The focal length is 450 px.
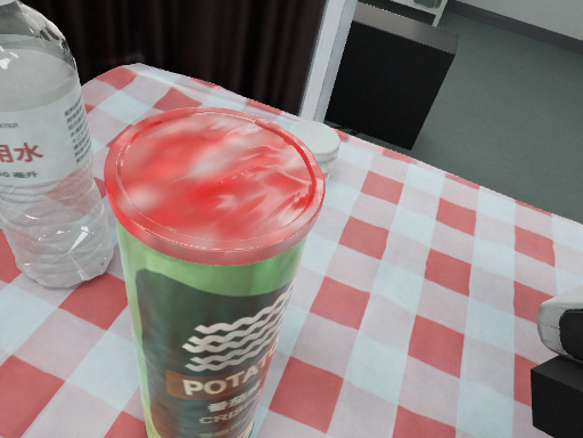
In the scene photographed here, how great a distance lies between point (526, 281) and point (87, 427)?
14.78 inches

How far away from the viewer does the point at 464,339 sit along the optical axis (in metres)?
0.360

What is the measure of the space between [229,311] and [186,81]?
461mm

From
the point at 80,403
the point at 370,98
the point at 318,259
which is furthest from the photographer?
the point at 370,98

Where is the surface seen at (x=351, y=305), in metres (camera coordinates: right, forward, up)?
(0.048, 0.360, -0.068)

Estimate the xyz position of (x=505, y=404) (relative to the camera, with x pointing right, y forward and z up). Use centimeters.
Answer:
(15.4, 32.6, -13.3)

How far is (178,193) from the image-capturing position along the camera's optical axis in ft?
0.438

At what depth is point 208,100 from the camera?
0.524m

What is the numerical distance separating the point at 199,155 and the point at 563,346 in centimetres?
15.7

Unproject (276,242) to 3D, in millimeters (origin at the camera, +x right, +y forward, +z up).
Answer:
(-4, 126, -7)

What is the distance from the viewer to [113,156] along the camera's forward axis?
0.138 meters

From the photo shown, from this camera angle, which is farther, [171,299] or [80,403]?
[80,403]

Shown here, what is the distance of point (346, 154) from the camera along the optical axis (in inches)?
19.84

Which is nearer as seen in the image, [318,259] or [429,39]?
[318,259]

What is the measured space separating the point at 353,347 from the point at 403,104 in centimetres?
153.9

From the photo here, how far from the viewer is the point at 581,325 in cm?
17.0

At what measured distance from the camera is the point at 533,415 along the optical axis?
182mm

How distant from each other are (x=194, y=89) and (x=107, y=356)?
344mm

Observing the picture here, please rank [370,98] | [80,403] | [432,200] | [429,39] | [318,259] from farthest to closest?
[370,98]
[429,39]
[432,200]
[318,259]
[80,403]

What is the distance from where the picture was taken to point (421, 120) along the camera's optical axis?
1743 mm

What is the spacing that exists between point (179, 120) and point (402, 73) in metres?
1.636

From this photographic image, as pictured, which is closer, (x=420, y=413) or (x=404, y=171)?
(x=420, y=413)

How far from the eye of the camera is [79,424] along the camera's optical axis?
0.266m
